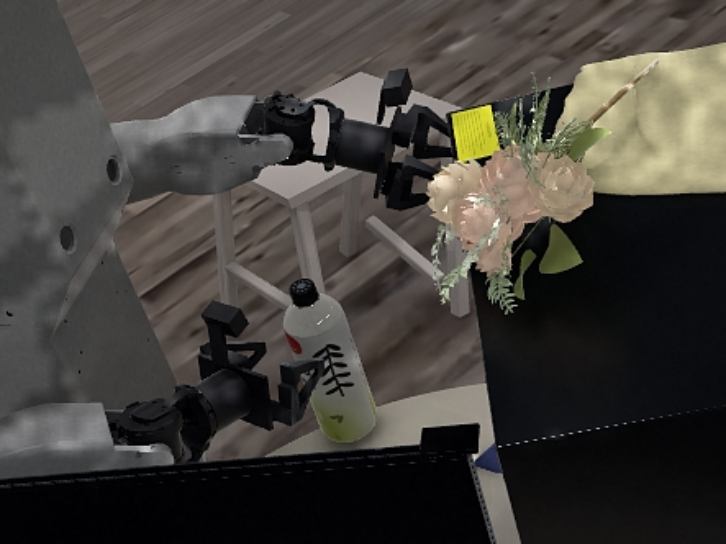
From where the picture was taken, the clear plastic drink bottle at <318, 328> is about 135.4 cm away.
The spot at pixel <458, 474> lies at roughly 75.3 cm from the camera.
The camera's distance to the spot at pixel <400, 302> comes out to 282.7 cm.
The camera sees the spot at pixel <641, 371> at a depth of 76.2 cm.
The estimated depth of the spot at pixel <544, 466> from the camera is 75.0 cm.
